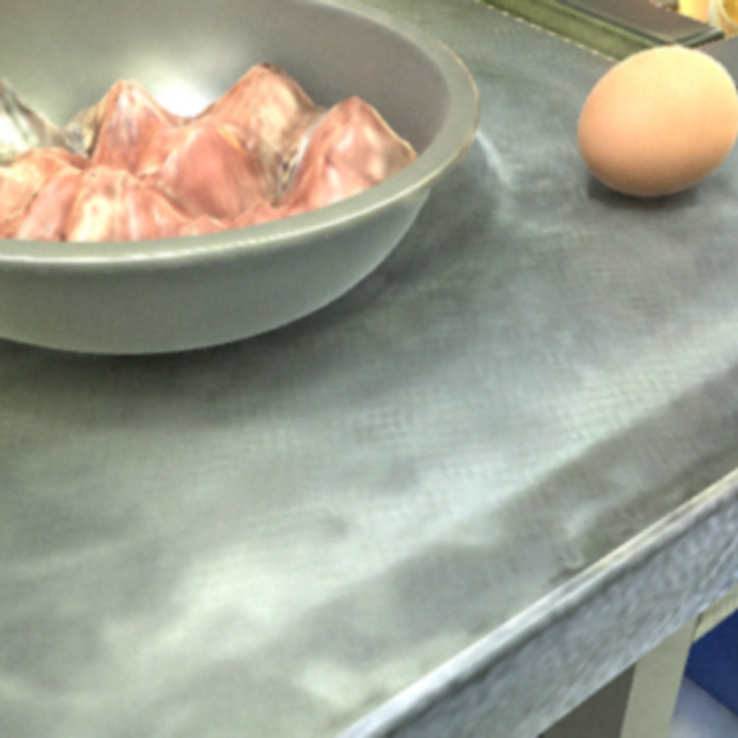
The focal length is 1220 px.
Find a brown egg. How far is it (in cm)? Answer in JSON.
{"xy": [630, 113], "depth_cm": 34.6}
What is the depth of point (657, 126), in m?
0.35
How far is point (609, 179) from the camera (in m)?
0.36
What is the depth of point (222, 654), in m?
0.22
